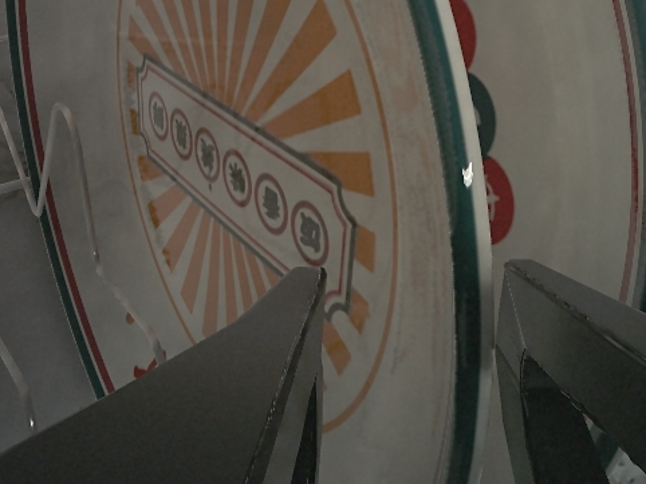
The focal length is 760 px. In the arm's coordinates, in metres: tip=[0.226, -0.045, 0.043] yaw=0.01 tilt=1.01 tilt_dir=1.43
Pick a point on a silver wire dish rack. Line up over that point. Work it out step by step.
Silver wire dish rack: pixel (26, 184)
Spot straight below the gripper: (310, 419)
Error right in the image: about -0.080 m
Error up in the image: about 0.086 m
Image right, in the arm's axes = (cos(yaw), sin(yaw)) = (cos(0.01), sin(0.01)) = (1.000, 0.010)
Image up, in the arm's axes = (-sin(yaw), cos(yaw)) = (-0.010, 1.000)
Move = error right * image right + error up * image up = -0.080 * (1.000, 0.010) + 0.086 * (-0.010, 1.000) = (-0.081, 0.085) m
Goal = tip + move = (0.226, -0.045) + (-0.081, 0.085) = (0.145, 0.040) m
Distance to move = sqrt((-0.081)^2 + 0.085^2) = 0.117 m
Lined up before the move (within 0.02 m)? 0.117 >= 0.02, so no
